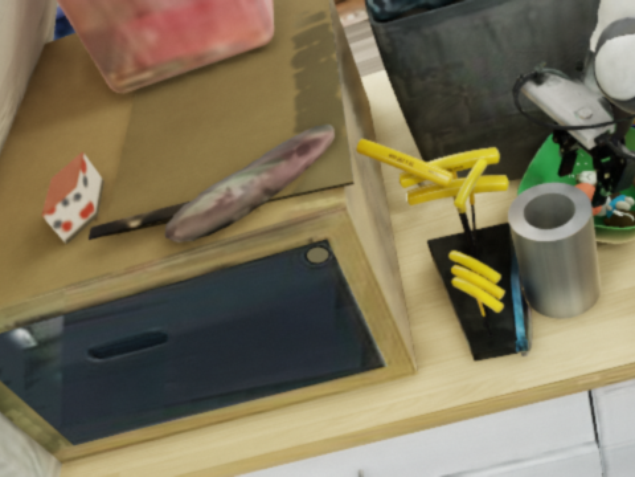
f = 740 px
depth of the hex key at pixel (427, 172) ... 36.8in
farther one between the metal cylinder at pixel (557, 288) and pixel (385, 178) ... Pixel (385, 178)
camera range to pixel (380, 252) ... 38.0in
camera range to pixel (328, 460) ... 41.1in
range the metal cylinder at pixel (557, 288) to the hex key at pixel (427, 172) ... 8.7in
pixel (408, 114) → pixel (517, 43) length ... 7.4in
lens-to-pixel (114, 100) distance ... 44.0in
